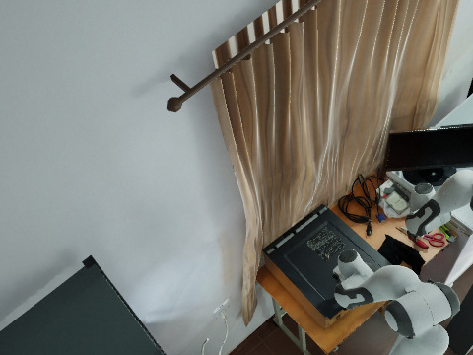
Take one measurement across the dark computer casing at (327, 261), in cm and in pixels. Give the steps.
Physical size ≈ 36.1 cm
Edges: (300, 288), (357, 234)
Size in pixels = √((357 − 300)² + (288 − 234)²) = 79 px
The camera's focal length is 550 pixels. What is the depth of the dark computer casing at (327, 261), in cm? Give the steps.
Distance from the camera = focal length × physical size / size in pixels = 550 × 36.1 / 79 = 251.3 cm
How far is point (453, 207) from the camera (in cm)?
200.7
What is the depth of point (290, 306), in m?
2.526
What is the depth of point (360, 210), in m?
2.706
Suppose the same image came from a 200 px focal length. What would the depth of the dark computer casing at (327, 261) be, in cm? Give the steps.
Distance from the camera = focal length × physical size / size in pixels = 200 × 36.1 / 79 = 91.4 cm
